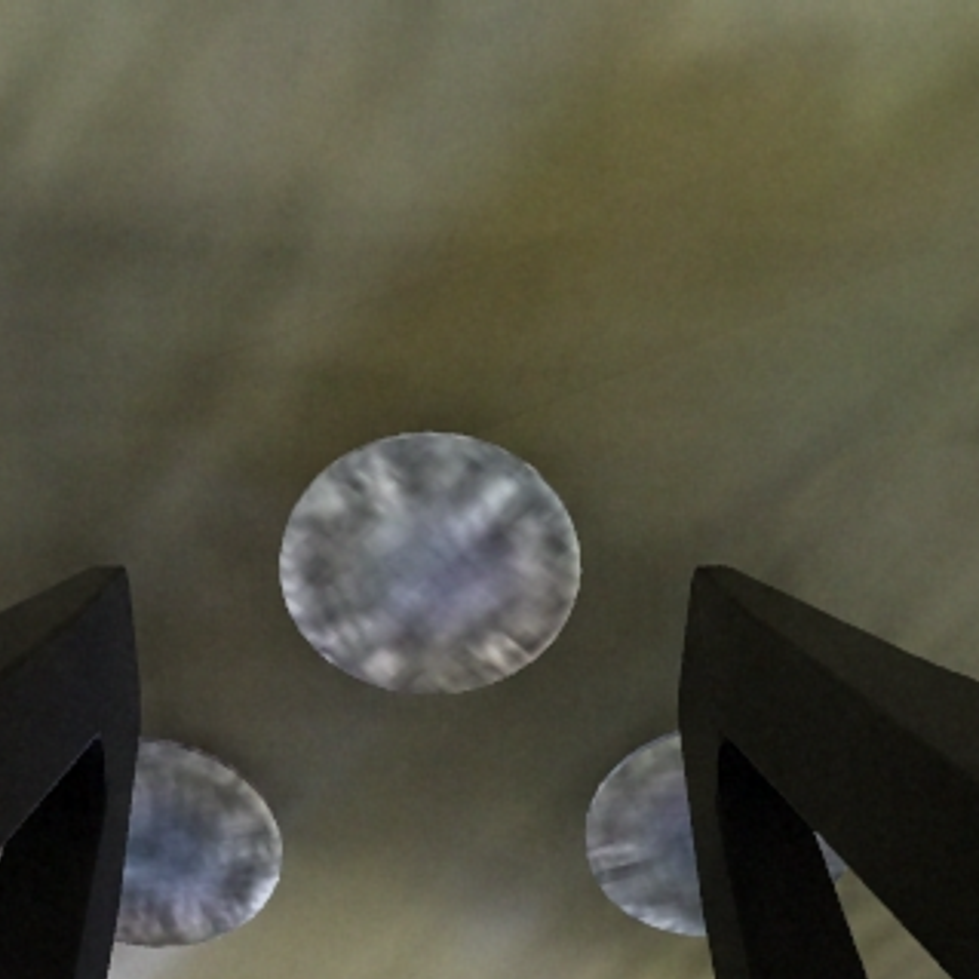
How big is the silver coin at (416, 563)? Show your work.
True span ≈ 2.5 cm
Edges: (279, 563), (579, 563)
Apparent span = 579 - 279 = 300 px
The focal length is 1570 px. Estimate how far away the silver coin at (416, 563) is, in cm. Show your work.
Distance = focal length * true span / apparent span = 1570 * 2.5 / 300 = 13.1 cm
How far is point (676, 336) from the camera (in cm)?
12.2
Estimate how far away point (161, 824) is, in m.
0.15
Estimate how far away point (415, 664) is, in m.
0.14
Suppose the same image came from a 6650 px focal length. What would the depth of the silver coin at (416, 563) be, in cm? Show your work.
Distance = focal length * true span / apparent span = 6650 * 2.5 / 300 = 55.4 cm
